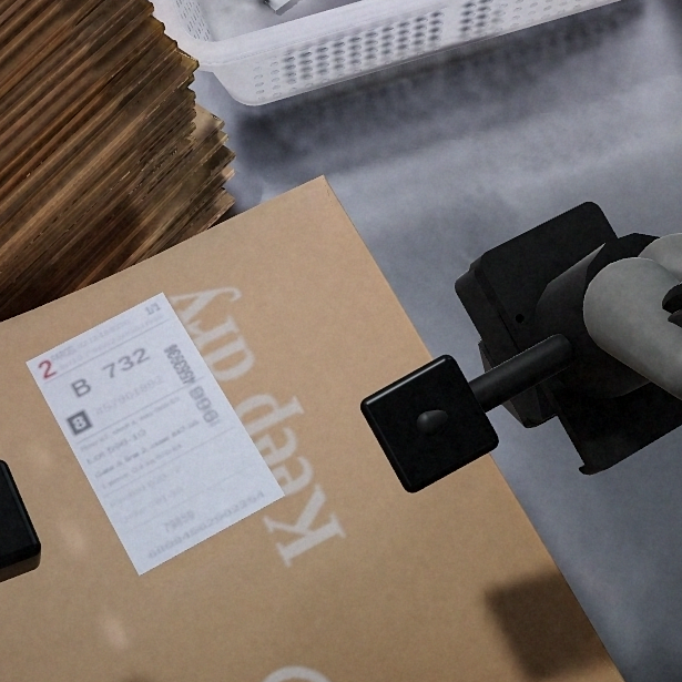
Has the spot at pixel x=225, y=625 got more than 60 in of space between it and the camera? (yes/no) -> No.
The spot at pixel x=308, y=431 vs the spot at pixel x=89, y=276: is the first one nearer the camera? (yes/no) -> Yes.
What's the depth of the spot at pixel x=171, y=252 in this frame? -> 31.3 in.
